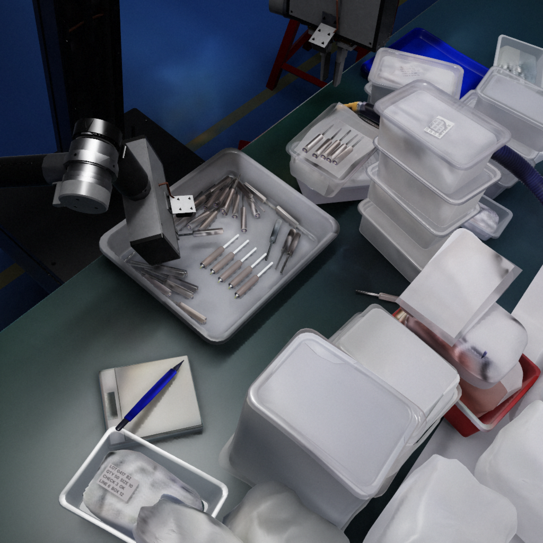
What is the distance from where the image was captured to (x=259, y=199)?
3.439 ft

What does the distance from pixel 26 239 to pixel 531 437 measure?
111.1cm

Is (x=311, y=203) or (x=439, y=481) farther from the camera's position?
(x=311, y=203)

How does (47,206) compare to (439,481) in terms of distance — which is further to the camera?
(47,206)

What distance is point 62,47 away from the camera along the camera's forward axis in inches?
43.99

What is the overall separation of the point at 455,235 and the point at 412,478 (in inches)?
13.48

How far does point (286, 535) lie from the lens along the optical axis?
2.169ft

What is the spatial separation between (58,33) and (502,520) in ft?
3.44

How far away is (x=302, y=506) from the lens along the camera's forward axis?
27.46 inches

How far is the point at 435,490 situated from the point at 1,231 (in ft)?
3.72

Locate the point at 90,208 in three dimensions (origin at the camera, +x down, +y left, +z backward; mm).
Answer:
(-67, 192, -642)

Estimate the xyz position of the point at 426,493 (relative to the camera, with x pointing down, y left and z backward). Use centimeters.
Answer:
(25.4, -17.7, -68.8)

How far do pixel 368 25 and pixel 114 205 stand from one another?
0.84 meters

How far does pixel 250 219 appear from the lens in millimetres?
1027

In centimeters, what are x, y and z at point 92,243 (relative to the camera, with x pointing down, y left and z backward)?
(-6.6, 41.4, -139.5)

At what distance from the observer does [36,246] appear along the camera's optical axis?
1.36 metres

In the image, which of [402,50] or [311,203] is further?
[402,50]

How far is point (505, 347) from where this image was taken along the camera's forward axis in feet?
2.67

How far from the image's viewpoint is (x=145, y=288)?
34.25 inches

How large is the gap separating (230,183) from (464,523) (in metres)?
0.65

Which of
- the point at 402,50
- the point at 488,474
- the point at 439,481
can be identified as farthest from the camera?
the point at 402,50

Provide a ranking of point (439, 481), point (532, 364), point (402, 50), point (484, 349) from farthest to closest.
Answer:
point (402, 50), point (532, 364), point (484, 349), point (439, 481)

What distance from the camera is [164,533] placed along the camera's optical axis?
2.063ft
